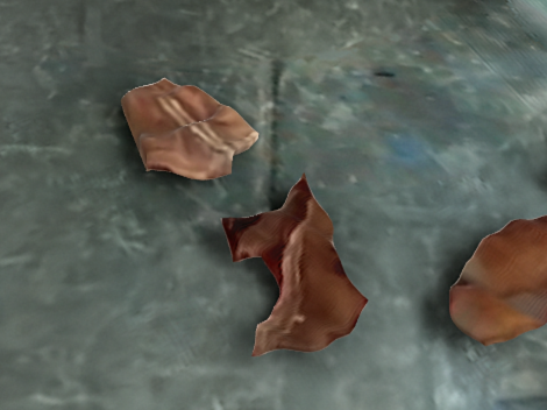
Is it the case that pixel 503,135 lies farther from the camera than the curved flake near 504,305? Yes
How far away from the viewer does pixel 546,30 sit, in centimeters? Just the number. 18.0
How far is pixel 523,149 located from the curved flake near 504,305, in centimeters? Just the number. 4.0
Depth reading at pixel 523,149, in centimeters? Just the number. 16.2
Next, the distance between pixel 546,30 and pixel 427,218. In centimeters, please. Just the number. 6.0
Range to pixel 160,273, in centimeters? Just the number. 15.2
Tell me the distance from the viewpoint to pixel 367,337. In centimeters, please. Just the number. 14.2
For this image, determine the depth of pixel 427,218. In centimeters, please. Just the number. 15.4
